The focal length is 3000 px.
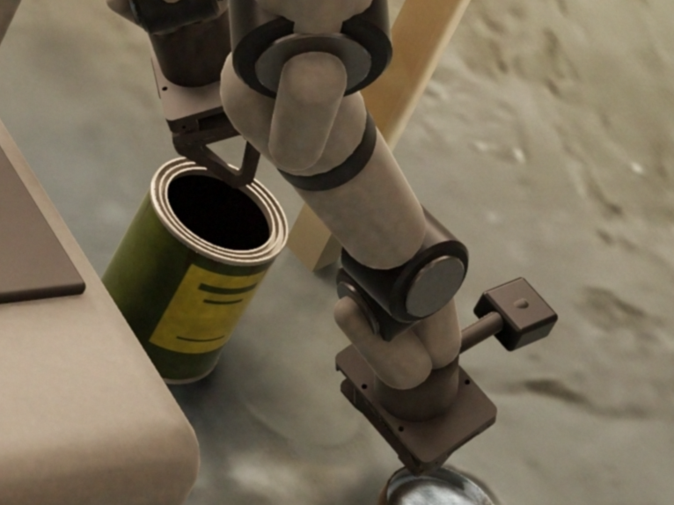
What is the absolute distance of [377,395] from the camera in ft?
6.616

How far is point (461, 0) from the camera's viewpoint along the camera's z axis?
214.4 cm

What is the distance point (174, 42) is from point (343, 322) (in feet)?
0.704

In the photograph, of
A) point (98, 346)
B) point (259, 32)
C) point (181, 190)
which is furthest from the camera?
point (181, 190)

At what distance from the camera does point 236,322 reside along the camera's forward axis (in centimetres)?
209.1

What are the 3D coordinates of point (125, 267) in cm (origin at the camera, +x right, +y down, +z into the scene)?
(-14.6, 1.0, 206.6)

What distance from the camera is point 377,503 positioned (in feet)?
6.898

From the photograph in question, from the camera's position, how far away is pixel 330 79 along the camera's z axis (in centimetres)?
161.8

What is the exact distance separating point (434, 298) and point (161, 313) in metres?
0.250

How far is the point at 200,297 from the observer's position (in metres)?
2.045

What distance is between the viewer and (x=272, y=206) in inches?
82.10

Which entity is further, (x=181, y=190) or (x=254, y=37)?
(x=181, y=190)

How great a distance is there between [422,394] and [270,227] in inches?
7.05

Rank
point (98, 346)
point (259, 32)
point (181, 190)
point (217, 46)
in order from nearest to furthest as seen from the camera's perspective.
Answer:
point (259, 32) < point (98, 346) < point (217, 46) < point (181, 190)

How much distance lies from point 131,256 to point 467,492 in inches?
11.84

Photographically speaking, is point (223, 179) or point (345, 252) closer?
point (345, 252)

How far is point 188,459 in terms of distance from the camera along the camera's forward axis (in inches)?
70.09

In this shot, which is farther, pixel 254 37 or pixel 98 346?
pixel 98 346

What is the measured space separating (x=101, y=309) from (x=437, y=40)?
43.8cm

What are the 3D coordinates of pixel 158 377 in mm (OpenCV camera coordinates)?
(-107, 75, 1809)

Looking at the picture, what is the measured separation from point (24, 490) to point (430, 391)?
1.198 feet

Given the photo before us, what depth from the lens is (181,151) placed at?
2.002 m

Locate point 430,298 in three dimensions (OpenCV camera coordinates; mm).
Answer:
(59, 29, 1884)
